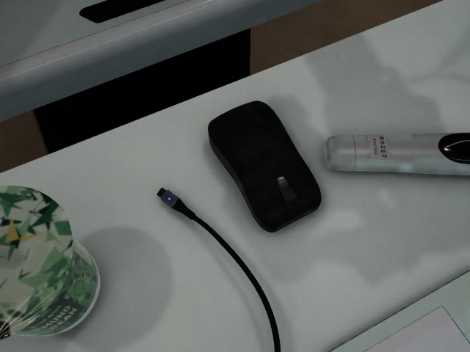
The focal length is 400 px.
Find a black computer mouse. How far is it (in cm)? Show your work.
Pixel: (291, 188)
Edge pixels: (231, 109), (297, 220)
Apparent size = √((297 − 231)² + (220 − 109)²) = 129 px
Actual size ≈ 11.4 cm
Depth = focal length × actual size / apparent size = 400 × 11.4 / 129 = 35.3 cm
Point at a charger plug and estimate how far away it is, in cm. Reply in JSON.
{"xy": [175, 204], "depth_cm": 34.5}
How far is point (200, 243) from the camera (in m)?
0.340
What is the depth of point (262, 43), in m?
1.418
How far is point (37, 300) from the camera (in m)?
0.224
